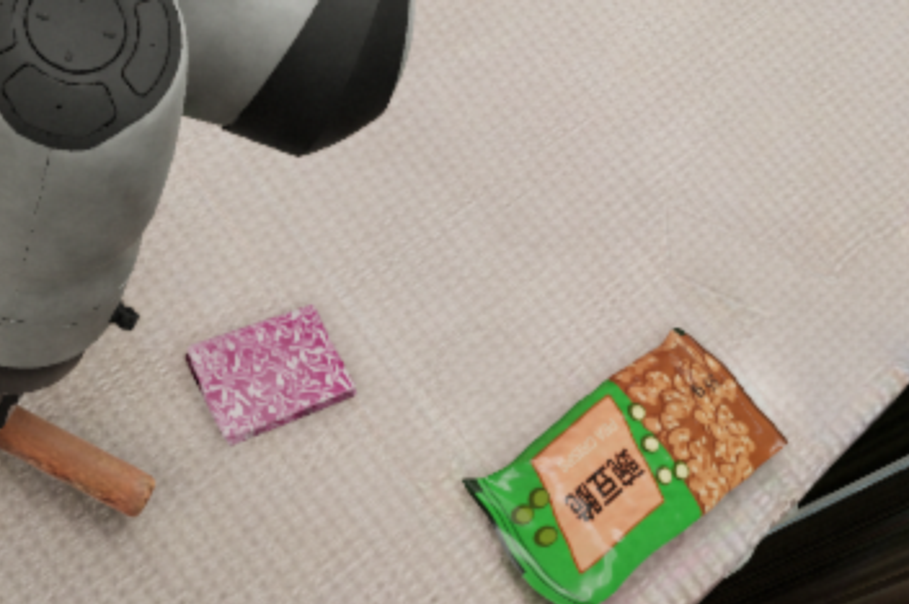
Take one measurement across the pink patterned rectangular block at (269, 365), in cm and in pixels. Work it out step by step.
Real size ≈ 5.8 cm
Edges: (253, 324), (289, 415)
Apparent size = √((289 − 253)² + (415 − 324)²) = 98 px
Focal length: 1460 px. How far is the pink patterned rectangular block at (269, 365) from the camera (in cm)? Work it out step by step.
Depth = focal length × real size / apparent size = 1460 × 5.8 / 98 = 86.4 cm
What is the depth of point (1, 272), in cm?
53.3
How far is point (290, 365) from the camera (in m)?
0.851
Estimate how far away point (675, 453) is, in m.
0.876
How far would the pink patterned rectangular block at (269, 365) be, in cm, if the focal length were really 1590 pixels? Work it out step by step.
Depth = focal length × real size / apparent size = 1590 × 5.8 / 98 = 94.1 cm
